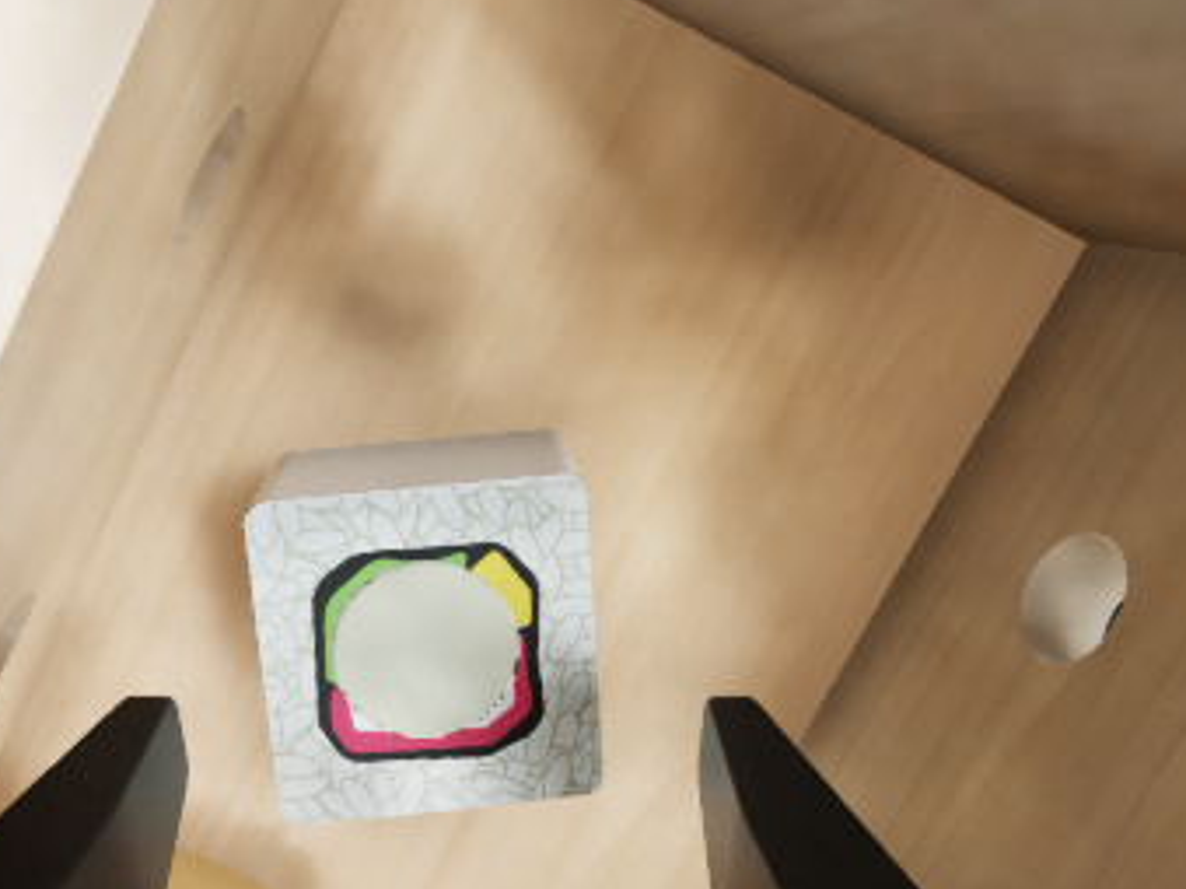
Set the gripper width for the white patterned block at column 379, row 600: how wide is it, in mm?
36 mm
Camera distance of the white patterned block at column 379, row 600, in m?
0.115 m
